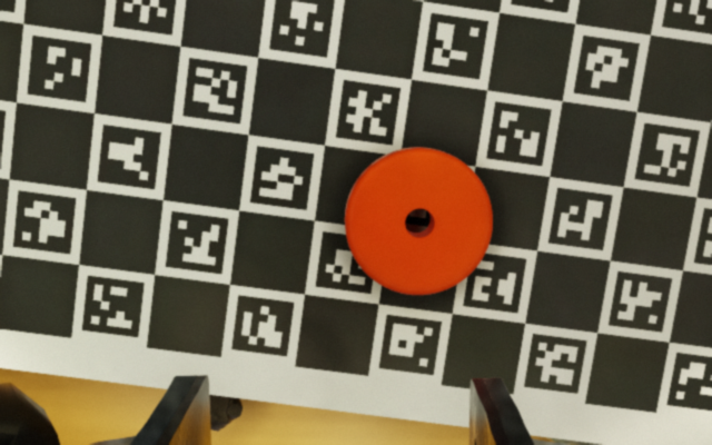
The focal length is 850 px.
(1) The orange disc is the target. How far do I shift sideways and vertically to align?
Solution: 1.3 in right / 1.4 in up
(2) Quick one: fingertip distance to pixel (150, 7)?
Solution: about 4.4 in
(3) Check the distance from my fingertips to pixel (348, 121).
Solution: about 3.1 in
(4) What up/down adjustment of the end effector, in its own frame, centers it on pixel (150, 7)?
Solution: 3.5 in up
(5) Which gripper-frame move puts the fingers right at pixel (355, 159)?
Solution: 0.1 in right / 2.0 in up / 1.9 in forward
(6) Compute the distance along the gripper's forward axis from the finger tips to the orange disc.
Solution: about 1.5 in
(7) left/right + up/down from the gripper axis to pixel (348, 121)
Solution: 0.1 in right / 2.4 in up
